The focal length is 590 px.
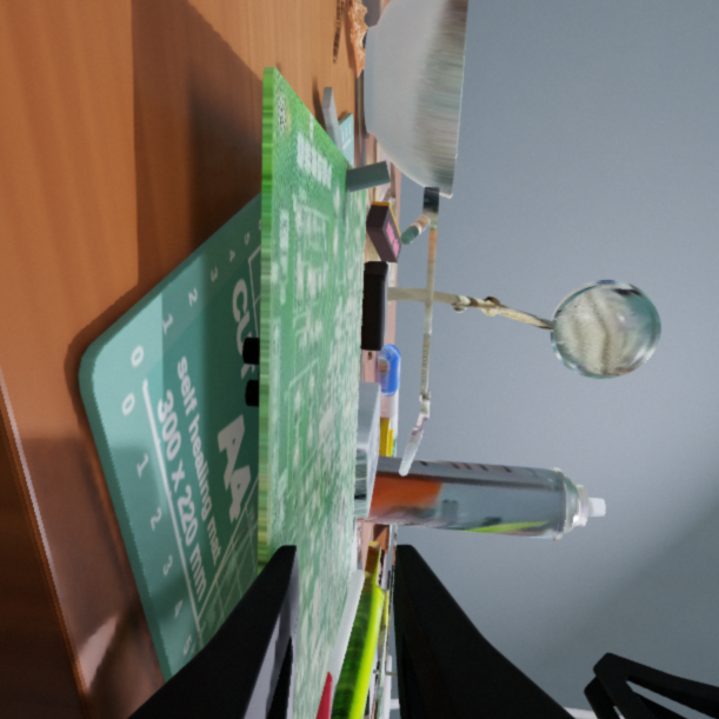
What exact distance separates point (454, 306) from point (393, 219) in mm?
63

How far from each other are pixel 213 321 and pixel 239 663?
0.057 metres

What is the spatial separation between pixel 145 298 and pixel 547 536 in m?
0.355

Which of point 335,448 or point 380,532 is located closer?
point 335,448

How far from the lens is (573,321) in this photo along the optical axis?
0.329 m

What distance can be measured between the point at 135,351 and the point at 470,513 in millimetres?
331

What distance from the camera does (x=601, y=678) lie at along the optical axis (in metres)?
0.305

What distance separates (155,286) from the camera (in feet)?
0.276

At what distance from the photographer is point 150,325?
0.080 m

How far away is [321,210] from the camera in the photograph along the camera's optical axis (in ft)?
0.416

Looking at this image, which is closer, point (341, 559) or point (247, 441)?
point (247, 441)

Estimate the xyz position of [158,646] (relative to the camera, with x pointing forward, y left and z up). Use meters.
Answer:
(0.090, 0.031, -0.044)

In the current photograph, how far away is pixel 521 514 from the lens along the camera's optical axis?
37.1cm

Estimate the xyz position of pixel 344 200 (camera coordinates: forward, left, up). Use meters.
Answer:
(0.157, 0.004, 0.042)

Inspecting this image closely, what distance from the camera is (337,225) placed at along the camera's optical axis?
0.485ft

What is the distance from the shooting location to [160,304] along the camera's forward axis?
82mm

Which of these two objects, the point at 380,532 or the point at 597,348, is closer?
the point at 597,348
